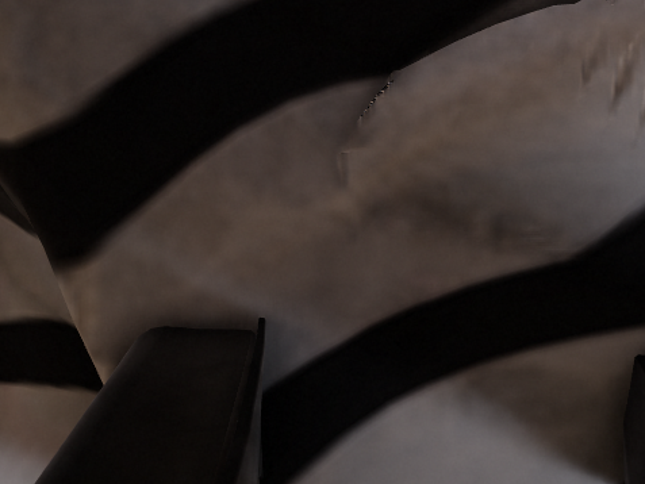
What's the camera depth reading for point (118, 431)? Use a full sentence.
The camera is separated from point (118, 431) by 6.4 cm.
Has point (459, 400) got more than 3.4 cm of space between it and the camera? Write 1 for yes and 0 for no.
1
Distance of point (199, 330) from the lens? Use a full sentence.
The photo places point (199, 330) at a depth of 7.5 cm.
